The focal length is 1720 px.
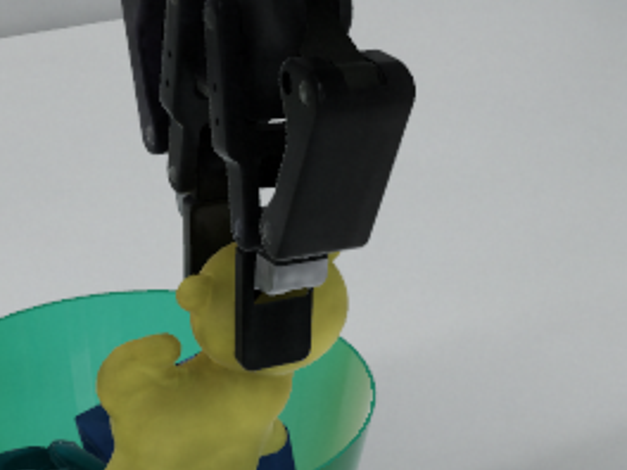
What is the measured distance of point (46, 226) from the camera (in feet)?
2.936

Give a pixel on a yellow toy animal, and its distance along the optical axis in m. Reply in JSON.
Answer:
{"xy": [207, 433], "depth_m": 0.504}

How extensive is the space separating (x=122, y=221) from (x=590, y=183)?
261 mm

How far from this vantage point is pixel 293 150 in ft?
1.411

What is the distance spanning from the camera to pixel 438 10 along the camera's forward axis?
126.6 centimetres

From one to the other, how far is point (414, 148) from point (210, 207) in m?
0.509

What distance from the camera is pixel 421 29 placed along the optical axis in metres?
1.222

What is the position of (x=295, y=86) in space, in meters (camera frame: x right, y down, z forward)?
(-0.004, -0.036, 0.424)

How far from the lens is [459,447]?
694 mm

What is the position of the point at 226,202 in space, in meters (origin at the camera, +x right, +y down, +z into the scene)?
(-0.025, -0.009, 0.509)

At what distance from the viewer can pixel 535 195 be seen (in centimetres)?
94.2

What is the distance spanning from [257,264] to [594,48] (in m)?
0.759

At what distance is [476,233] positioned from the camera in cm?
89.3

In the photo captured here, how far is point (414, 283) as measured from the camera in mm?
837

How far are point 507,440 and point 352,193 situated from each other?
284 mm
